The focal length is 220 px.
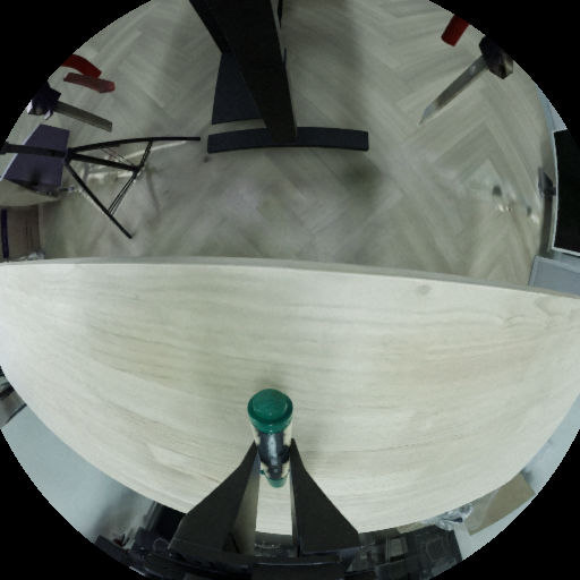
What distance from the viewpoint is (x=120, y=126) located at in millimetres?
659

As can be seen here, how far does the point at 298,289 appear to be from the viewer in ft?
0.342

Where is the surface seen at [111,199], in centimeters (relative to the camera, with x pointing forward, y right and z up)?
(76.9, -86.9, 43.9)

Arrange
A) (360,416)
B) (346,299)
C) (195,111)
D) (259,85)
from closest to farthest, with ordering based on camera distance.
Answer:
(346,299) → (360,416) → (259,85) → (195,111)

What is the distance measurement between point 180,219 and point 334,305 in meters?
0.866

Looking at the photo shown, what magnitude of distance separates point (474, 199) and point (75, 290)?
1.166 metres

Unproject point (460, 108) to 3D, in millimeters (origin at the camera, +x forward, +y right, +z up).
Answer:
(537, 771, 822)

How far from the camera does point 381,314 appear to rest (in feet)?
0.343

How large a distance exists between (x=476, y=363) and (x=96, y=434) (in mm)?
454

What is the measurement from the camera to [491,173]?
1.997 feet

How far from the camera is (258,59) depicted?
213mm

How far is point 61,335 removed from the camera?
13.5 cm

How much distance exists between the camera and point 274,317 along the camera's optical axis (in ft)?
0.357

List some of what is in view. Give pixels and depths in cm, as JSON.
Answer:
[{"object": "black tripod stand", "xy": [108, 144], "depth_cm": 40.7}, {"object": "marker", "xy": [273, 411], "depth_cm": 7.8}]

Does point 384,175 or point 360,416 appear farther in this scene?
point 384,175

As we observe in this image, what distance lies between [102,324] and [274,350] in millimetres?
132

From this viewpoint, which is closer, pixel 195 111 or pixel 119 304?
pixel 119 304

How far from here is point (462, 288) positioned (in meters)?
0.097
